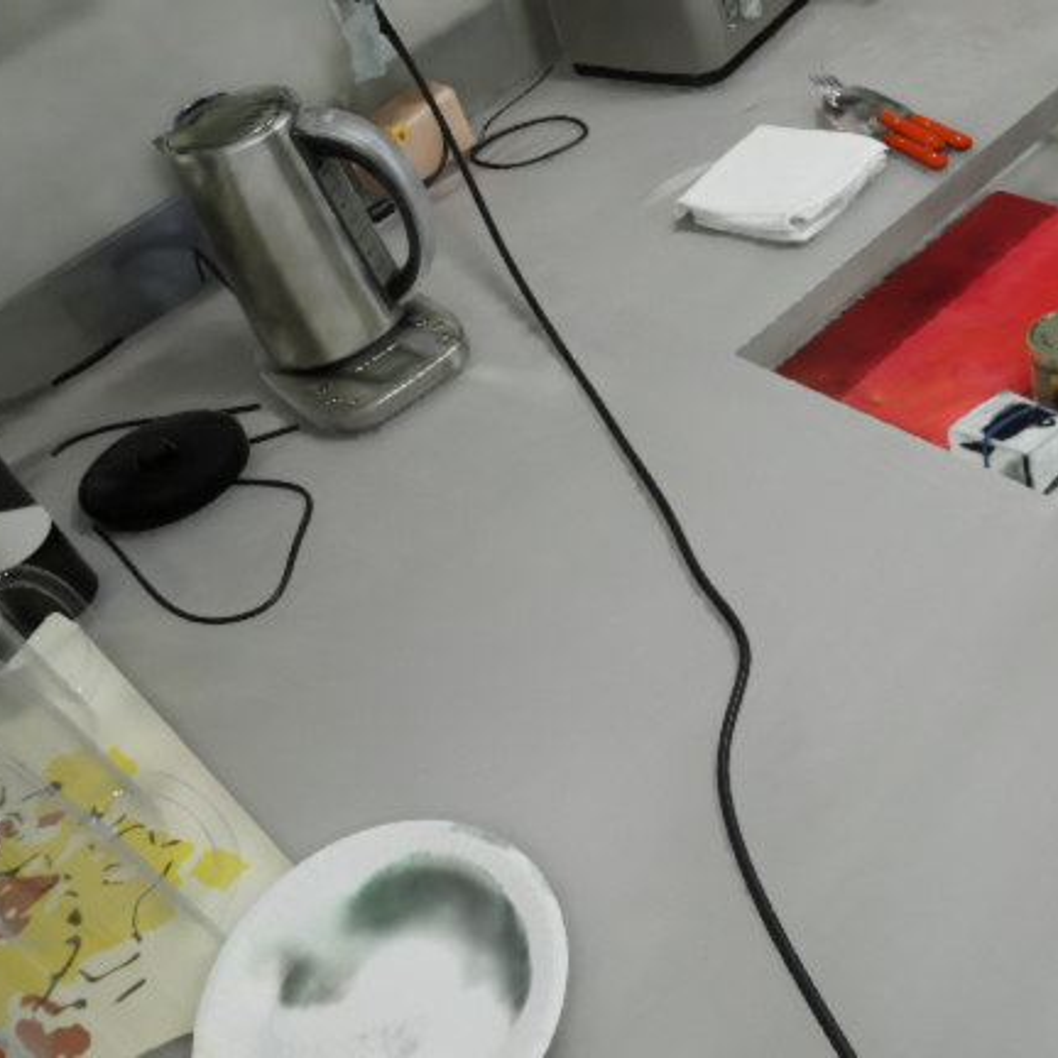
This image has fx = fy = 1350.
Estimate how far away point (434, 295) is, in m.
1.38
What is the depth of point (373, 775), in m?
0.95
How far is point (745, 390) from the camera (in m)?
1.14
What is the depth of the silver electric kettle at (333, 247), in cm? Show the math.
Physical span ≈ 24.9 cm
Endpoints: (249, 88), (381, 339)
Span in pixels = sqrt((381 - 249)^2 + (339 - 88)^2) = 284 px
Distance = focal length * physical span / span in pixels = 1350 * 24.9 / 284 = 118.4 cm
